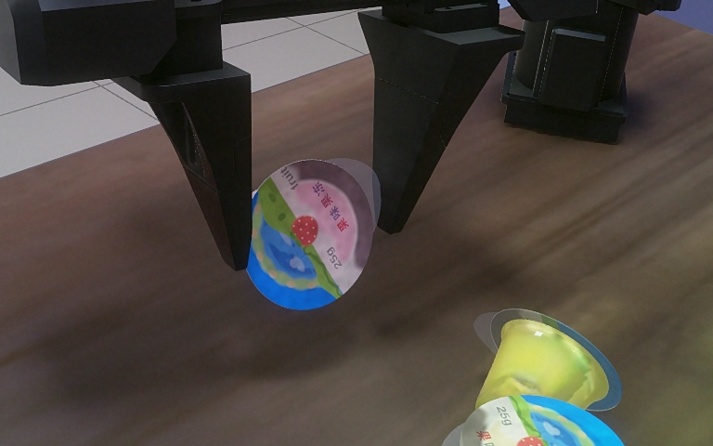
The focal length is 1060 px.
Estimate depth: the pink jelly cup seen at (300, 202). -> Roughly 343 mm.
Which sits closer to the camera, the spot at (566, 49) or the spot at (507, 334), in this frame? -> The spot at (507, 334).
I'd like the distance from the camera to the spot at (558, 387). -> Roughly 335 mm.
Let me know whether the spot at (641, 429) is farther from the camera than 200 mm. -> Yes.
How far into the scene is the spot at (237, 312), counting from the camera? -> Roughly 397 mm.
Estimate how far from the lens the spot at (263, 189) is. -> Roughly 335 mm.
